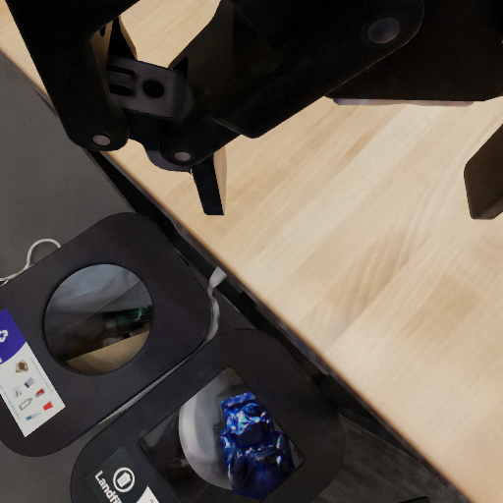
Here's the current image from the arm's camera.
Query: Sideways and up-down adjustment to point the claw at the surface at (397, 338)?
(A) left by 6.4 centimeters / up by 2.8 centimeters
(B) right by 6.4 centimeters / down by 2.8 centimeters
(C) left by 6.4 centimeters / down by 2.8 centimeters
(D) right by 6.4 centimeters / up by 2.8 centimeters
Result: (B)
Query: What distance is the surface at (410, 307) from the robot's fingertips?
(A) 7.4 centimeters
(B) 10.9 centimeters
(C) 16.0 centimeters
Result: (C)
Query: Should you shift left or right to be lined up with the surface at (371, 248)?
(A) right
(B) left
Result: (A)
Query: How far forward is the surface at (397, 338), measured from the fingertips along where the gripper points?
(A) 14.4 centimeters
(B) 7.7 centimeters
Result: (A)
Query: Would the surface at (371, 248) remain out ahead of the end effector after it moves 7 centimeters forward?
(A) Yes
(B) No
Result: (A)
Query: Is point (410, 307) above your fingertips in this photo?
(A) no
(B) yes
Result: (A)
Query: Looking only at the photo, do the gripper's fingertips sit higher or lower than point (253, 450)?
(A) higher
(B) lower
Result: (A)
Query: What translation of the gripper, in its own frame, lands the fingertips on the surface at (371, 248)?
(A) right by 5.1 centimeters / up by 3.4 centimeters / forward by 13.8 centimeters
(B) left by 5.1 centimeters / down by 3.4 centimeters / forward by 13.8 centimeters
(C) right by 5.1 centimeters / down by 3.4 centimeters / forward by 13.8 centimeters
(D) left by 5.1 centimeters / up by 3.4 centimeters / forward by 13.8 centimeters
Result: (A)
